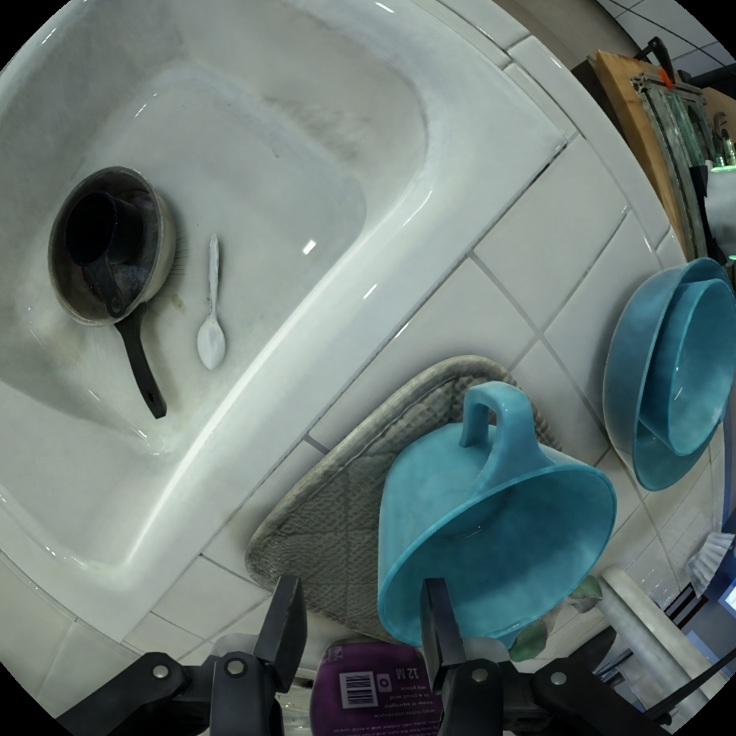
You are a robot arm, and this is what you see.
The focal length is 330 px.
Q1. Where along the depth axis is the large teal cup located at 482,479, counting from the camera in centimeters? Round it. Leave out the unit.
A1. 8

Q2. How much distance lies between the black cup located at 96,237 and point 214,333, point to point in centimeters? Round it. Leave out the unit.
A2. 20

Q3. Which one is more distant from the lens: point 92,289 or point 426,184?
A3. point 92,289

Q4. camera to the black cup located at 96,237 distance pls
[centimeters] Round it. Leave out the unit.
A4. 26

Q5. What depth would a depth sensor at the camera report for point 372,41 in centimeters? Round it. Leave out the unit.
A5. 11

